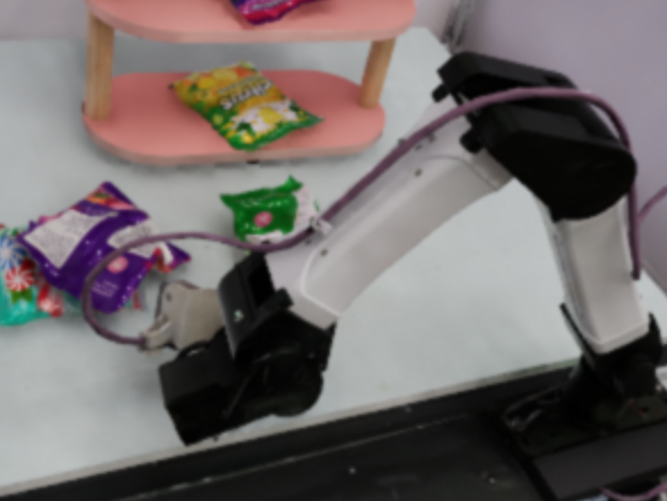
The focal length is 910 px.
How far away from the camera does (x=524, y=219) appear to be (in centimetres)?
117.7

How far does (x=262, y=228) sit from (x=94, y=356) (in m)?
0.24

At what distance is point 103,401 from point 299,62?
0.69 m

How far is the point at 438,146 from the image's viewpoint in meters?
0.60

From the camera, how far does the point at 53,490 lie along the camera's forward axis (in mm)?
780

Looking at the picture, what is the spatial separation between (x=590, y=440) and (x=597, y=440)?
0.45 inches

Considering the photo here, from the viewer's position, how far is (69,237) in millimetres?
901

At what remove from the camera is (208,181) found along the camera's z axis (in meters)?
1.11

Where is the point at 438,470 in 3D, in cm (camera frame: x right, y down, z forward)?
(9.8, 20.5, 85.2)

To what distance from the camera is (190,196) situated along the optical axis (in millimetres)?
1079

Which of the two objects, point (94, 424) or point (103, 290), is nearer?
point (94, 424)

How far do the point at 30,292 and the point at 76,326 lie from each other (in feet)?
0.18

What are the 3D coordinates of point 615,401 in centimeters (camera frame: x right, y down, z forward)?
(26.5, 14.2, 85.9)

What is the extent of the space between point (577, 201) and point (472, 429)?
34.7cm

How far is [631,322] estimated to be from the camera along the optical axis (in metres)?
0.77

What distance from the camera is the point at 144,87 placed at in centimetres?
117.7

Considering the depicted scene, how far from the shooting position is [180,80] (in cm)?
116.5

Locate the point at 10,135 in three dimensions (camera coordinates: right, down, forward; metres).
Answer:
(-0.388, -0.138, 1.098)

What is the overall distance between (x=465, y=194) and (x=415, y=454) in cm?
33.6
